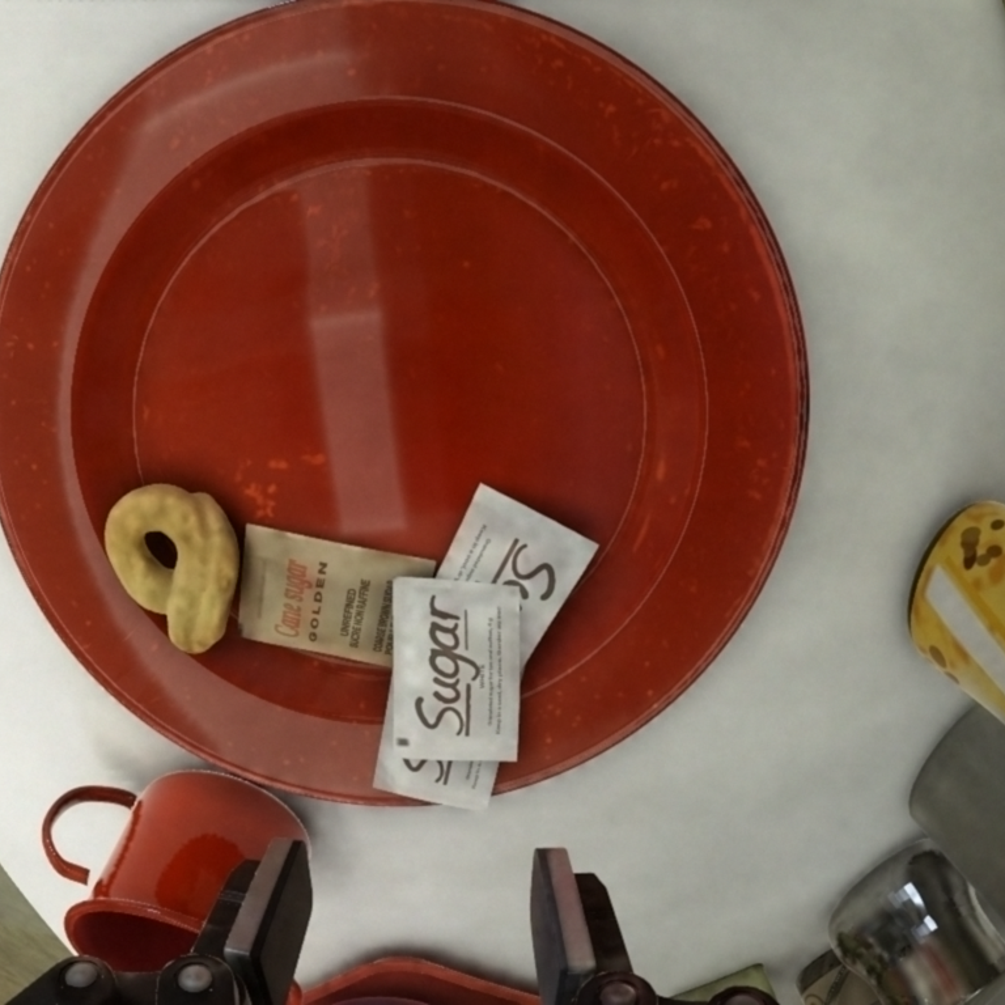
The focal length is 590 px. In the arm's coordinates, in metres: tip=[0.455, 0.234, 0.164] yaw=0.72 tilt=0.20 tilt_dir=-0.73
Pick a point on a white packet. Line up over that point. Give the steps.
White packet: pixel (466, 685)
Spot straight below the gripper: (420, 684)
Gap right in the picture ≈ 0.014 m
Gap up in the picture ≈ 0.001 m
Picture right, in the arm's axes = (cos(yaw), sin(yaw)) = (cos(0.72), sin(0.72)) = (0.752, 0.659)
Picture up, in the arm's axes = (-sin(yaw), cos(yaw)) = (-0.659, 0.752)
Move = gap right · picture right + gap up · picture up = 0.014 · (0.752, 0.659) + 0.001 · (-0.659, 0.752) = (0.010, 0.010) m
New position = tip + move = (0.455, 0.234) + (0.010, 0.010) = (0.465, 0.244) m
Length of the move = √(0.010² + 0.010²) = 0.014 m
Lined up to begin with (within 0.02 m)? 0.014 < 0.02, so yes
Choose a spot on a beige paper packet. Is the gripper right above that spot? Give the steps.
Beige paper packet: pixel (317, 573)
Spot straight below the gripper: (420, 684)
Gap right in the picture ≈ -0.033 m
Gap up in the picture ≈ 0.034 m
Picture right, in the arm's axes = (cos(yaw), sin(yaw)) = (cos(0.72), sin(0.72)) = (0.752, 0.659)
Picture up, in the arm's axes = (-sin(yaw), cos(yaw)) = (-0.659, 0.752)
Move = gap right · picture right + gap up · picture up = -0.033 · (0.752, 0.659) + 0.034 · (-0.659, 0.752) = (-0.047, 0.004) m
New position = tip + move = (0.455, 0.234) + (-0.047, 0.004) = (0.408, 0.238) m
Length of the move = √((-0.047)² + 0.004²) = 0.047 m
Lined up (within 0.02 m)? 0.047 ≥ 0.02, so no
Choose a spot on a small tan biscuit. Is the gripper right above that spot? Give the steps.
Small tan biscuit: pixel (190, 586)
Spot straight below the gripper: (420, 684)
Gap right in the picture ≈ -0.068 m
Gap up in the picture ≈ 0.037 m
Picture right, in the arm's axes = (cos(yaw), sin(yaw)) = (cos(0.72), sin(0.72)) = (0.752, 0.659)
Picture up, in the arm's axes = (-sin(yaw), cos(yaw)) = (-0.659, 0.752)
Move = gap right · picture right + gap up · picture up = -0.068 · (0.752, 0.659) + 0.037 · (-0.659, 0.752) = (-0.076, -0.017) m
New position = tip + move = (0.455, 0.234) + (-0.076, -0.017) = (0.379, 0.217) m
Length of the move = √((-0.076)² + (-0.017)²) = 0.078 m
Lined up (within 0.02 m)? 0.078 ≥ 0.02, so no
